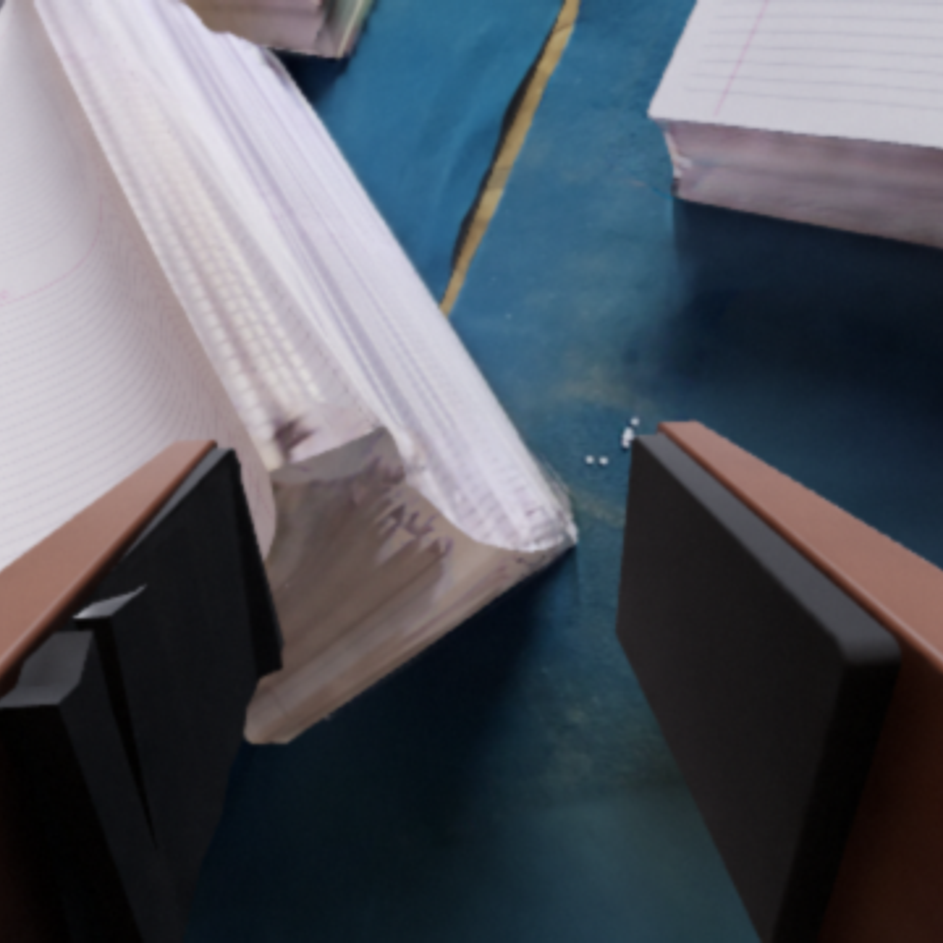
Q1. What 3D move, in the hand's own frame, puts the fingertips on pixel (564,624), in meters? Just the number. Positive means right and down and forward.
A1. (0.091, 0.223, 0.289)

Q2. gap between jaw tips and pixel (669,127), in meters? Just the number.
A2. 0.380

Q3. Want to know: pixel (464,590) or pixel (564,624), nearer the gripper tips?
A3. pixel (464,590)

